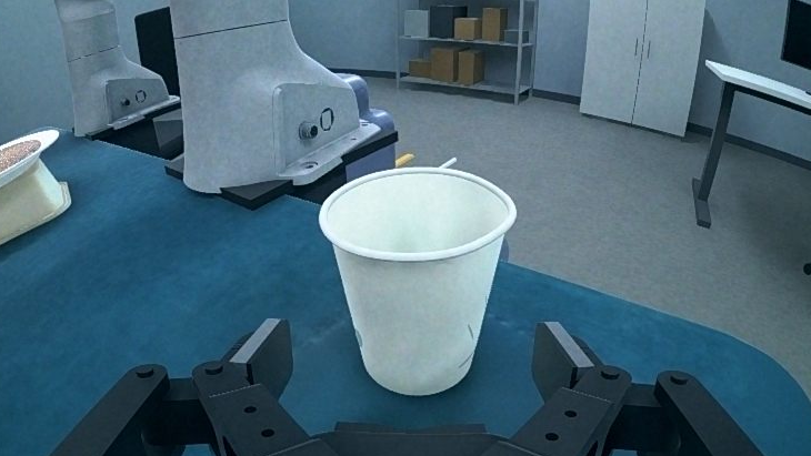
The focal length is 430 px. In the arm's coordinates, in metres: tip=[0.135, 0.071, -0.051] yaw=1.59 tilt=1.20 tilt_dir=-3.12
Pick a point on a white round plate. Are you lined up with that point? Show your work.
White round plate: at (24, 164)
Where the gripper would land if it went straight down: (413, 415)
Offset right in the image ≈ -0.396 m
Offset up in the image ≈ 0.192 m
Image right, in the arm's axes = (cos(yaw), sin(yaw)) = (cos(1.59), sin(1.59)) = (-0.019, 1.000)
Image up, in the arm's axes = (-sin(yaw), cos(yaw)) = (-1.000, -0.019)
Move = offset right × image right + offset up × image up = -0.396 × (-0.019, 1.000) + 0.192 × (-1.000, -0.019) = (-0.184, -0.400) m
Goal = tip + move = (0.135, 0.071) + (-0.184, -0.400) = (-0.049, -0.329) m
Distance to move = √((-0.184)² + (-0.400)²) = 0.440 m
Lined up (within 0.02 m)? 0.440 ≥ 0.02, so no
